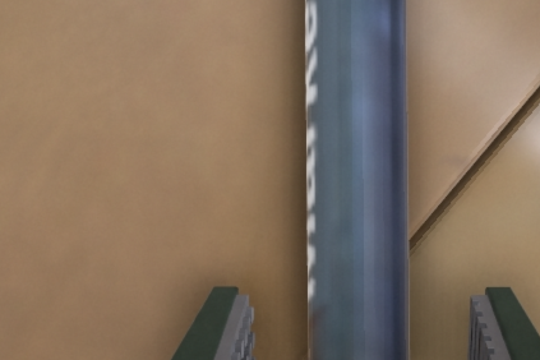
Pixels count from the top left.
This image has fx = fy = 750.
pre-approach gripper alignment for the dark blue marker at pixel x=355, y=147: 0.1 centimetres left; 3.8 centimetres up
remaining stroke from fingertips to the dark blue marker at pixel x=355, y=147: 0.5 centimetres
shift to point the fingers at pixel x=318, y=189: 0.8 centimetres left; 2.9 centimetres up
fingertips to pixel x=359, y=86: 4.9 centimetres
